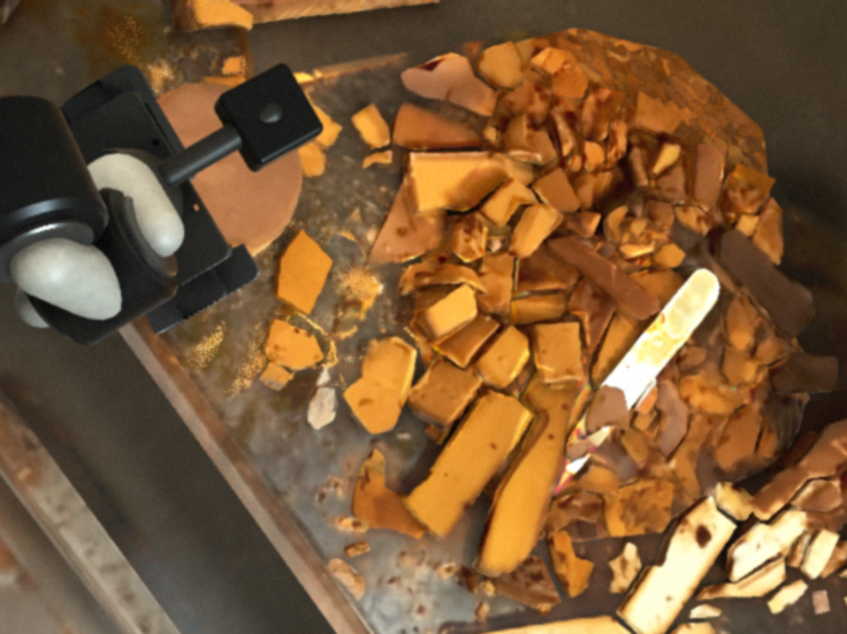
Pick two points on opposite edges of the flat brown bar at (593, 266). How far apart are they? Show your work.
True size ≈ 10.4 cm
Edge pixels: (558, 238), (652, 314)
Size in pixels = √((652 - 558)² + (314 - 238)²) = 121 px
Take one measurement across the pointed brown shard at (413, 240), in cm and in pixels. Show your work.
True size ≈ 5.0 cm
Edge pixels: (380, 226), (432, 249)
Size in pixels = √((432 - 380)² + (249 - 226)²) = 57 px
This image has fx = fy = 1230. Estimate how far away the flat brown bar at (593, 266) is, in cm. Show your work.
Depth = focal length · true size / size in pixels = 1230 · 10.4 / 121 = 105.7 cm
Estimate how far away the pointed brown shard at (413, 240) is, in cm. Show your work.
Depth = focal length · true size / size in pixels = 1230 · 5.0 / 57 = 107.9 cm
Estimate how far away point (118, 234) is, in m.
0.530
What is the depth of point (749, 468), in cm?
114.2
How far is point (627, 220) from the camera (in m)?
1.073
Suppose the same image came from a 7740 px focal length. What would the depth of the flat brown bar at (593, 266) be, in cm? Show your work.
Depth = focal length · true size / size in pixels = 7740 · 10.4 / 121 = 665.3 cm
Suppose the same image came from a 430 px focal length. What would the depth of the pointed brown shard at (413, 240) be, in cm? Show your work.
Depth = focal length · true size / size in pixels = 430 · 5.0 / 57 = 37.7 cm
